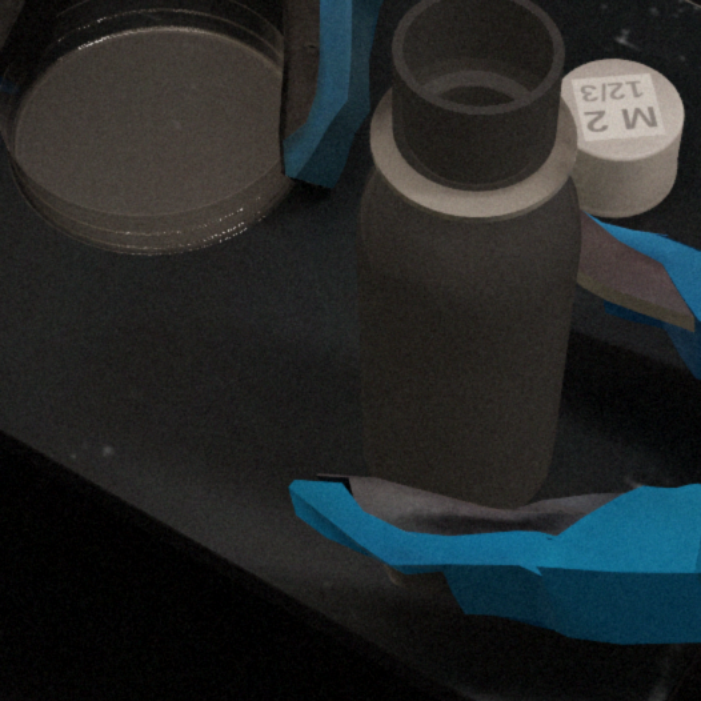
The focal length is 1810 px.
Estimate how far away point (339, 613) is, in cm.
47.1
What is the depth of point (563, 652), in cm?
46.8
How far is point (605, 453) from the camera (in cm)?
50.1
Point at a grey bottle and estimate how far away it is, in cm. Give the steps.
Location: (437, 393)
Endpoints: (357, 254), (579, 254)
Apparent size = 579 - 357 = 222 px
True size ≈ 5.0 cm
Depth = focal length × true size / apparent size = 1810 × 5.0 / 222 = 40.8 cm
